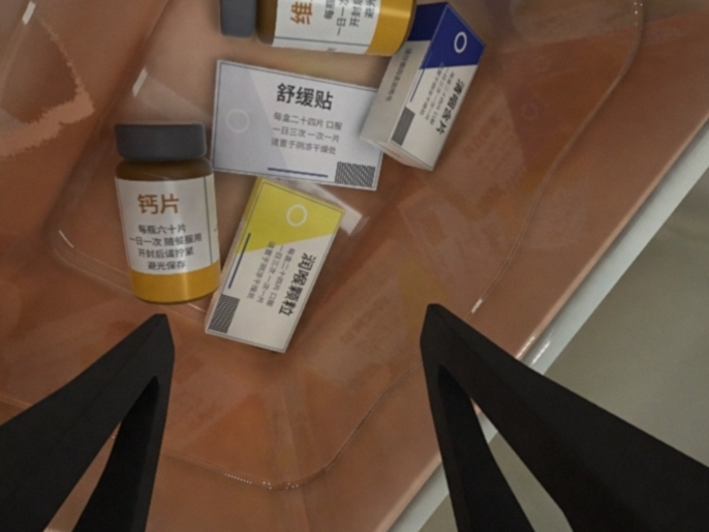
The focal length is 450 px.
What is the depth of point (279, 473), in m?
0.24
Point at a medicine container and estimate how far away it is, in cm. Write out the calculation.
Location: (170, 209)
Endpoints: (163, 160), (173, 305)
Size in the image = sqrt((173 - 163)**2 + (305 - 160)**2) = 145 px
Actual size ~ 8.1 cm
Depth = focal length * actual size / size in the image = 450 * 8.1 / 145 = 25.1 cm
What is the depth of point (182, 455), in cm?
21.9
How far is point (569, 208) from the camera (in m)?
0.19
